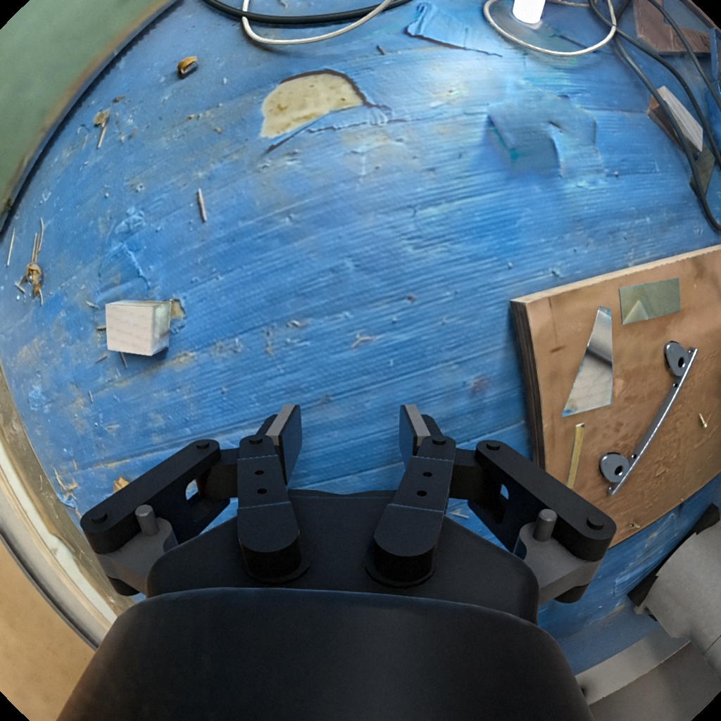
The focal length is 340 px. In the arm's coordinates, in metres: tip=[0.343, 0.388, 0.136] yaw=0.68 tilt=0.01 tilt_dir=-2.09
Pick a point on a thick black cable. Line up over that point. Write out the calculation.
Thick black cable: pixel (281, 19)
Spot straight below the gripper: (353, 390)
Offset right in the image ≈ -0.050 m
Offset up in the image ≈ 0.263 m
Image right, in the arm's axes = (cos(yaw), sin(yaw)) = (cos(0.68), sin(0.68)) = (0.778, 0.629)
Image up, in the arm's axes = (-sin(yaw), cos(yaw)) = (-0.629, 0.778)
Move = offset right × image right + offset up × image up = -0.050 × (0.778, 0.629) + 0.263 × (-0.629, 0.778) = (-0.204, 0.173) m
New position = tip + move = (0.343, 0.388) + (-0.204, 0.173) = (0.139, 0.561) m
Length of the move = √((-0.204)² + 0.173²) = 0.267 m
Lined up before moving (within 0.02 m)? 0.267 ≥ 0.02, so no
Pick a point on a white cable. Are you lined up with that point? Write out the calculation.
White cable: pixel (367, 17)
Spot straight below the gripper: (353, 390)
Offset right in the image ≈ 0.009 m
Offset up in the image ≈ 0.236 m
Image right, in the arm's axes = (cos(yaw), sin(yaw)) = (cos(0.68), sin(0.68)) = (0.778, 0.629)
Image up, in the arm's axes = (-sin(yaw), cos(yaw)) = (-0.629, 0.778)
Move = offset right × image right + offset up × image up = 0.009 × (0.778, 0.629) + 0.236 × (-0.629, 0.778) = (-0.141, 0.189) m
New position = tip + move = (0.343, 0.388) + (-0.141, 0.189) = (0.202, 0.577) m
Length of the move = √((-0.141)² + 0.189²) = 0.236 m
Lined up (within 0.02 m)? 0.236 ≥ 0.02, so no
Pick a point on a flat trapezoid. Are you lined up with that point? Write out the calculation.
Flat trapezoid: pixel (588, 385)
Spot straight below the gripper: (353, 390)
Offset right in the image ≈ 0.150 m
Offset up in the image ≈ 0.009 m
Image right, in the arm's axes = (cos(yaw), sin(yaw)) = (cos(0.68), sin(0.68)) = (0.778, 0.629)
Image up, in the arm's axes = (-sin(yaw), cos(yaw)) = (-0.629, 0.778)
Move = offset right × image right + offset up × image up = 0.150 × (0.778, 0.629) + 0.009 × (-0.629, 0.778) = (0.111, 0.101) m
New position = tip + move = (0.343, 0.388) + (0.111, 0.101) = (0.454, 0.489) m
Length of the move = √(0.111² + 0.101²) = 0.150 m
Lined up (within 0.02 m)? 0.150 ≥ 0.02, so no
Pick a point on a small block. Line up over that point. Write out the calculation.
Small block: pixel (126, 316)
Spot straight below the gripper: (353, 390)
Offset right in the image ≈ -0.143 m
Offset up in the image ≈ 0.052 m
Image right, in the arm's axes = (cos(yaw), sin(yaw)) = (cos(0.68), sin(0.68)) = (0.778, 0.629)
Image up, in the arm's axes = (-sin(yaw), cos(yaw)) = (-0.629, 0.778)
Move = offset right × image right + offset up × image up = -0.143 × (0.778, 0.629) + 0.052 × (-0.629, 0.778) = (-0.144, -0.049) m
New position = tip + move = (0.343, 0.388) + (-0.144, -0.049) = (0.199, 0.339) m
Length of the move = √((-0.144)² + (-0.049)²) = 0.152 m
Lined up before moving (within 0.02 m)? 0.152 ≥ 0.02, so no
